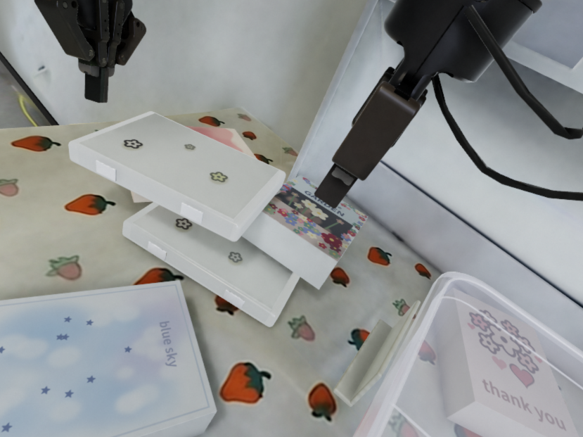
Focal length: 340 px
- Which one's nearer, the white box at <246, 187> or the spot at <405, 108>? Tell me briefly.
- It looks like the spot at <405, 108> is nearer.
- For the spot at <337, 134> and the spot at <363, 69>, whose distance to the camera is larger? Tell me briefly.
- The spot at <337, 134>, it's more distant.
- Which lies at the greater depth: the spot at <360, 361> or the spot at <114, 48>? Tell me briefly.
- That's the spot at <114, 48>.
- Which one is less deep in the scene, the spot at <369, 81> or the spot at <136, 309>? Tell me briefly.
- The spot at <136, 309> is nearer.
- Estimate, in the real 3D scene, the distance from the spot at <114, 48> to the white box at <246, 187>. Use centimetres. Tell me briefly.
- ~21.1 centimeters
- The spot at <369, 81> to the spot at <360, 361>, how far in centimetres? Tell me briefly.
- My estimate is 39.4 centimeters.
